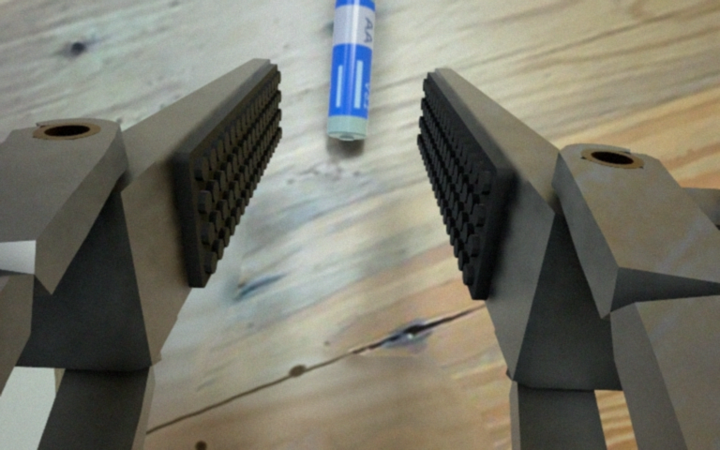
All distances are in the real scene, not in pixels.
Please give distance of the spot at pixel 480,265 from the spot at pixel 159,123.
Around 4.9cm, point to point.

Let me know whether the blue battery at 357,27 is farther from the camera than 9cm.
yes

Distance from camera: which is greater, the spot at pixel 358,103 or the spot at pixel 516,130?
The spot at pixel 358,103.

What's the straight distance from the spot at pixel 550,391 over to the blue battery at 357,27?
Around 13.8cm.

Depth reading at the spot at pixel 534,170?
Close to 5.9cm.

